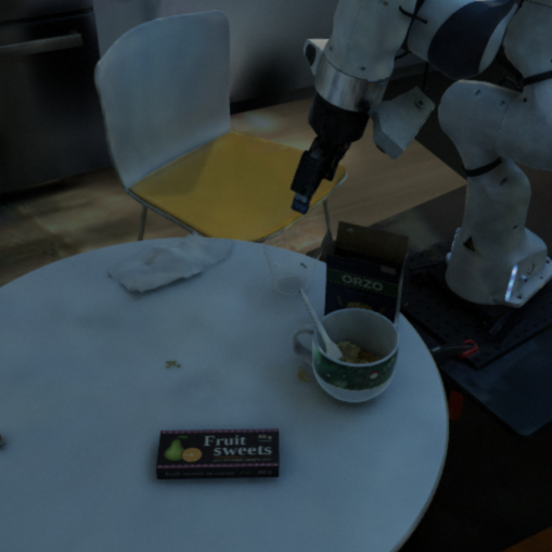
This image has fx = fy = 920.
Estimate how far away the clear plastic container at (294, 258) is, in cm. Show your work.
Physical span: about 10.1 cm
Edge pixels: (285, 231), (306, 289)
Apparent span = sqrt((306 - 285)^2 + (289 - 231)^2) = 62 px
Depth = focal length * physical span / apparent span = 920 * 10.1 / 62 = 149.9 cm
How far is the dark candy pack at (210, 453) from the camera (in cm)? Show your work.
Physical span: about 15.2 cm
Edge pixels: (158, 454), (278, 453)
Apparent span = sqrt((278 - 158)^2 + (454 - 453)^2) = 120 px
Depth = focal length * physical span / apparent span = 920 * 15.2 / 120 = 116.5 cm
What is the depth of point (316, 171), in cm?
114.0
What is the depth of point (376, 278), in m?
1.31
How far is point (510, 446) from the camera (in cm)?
262.5
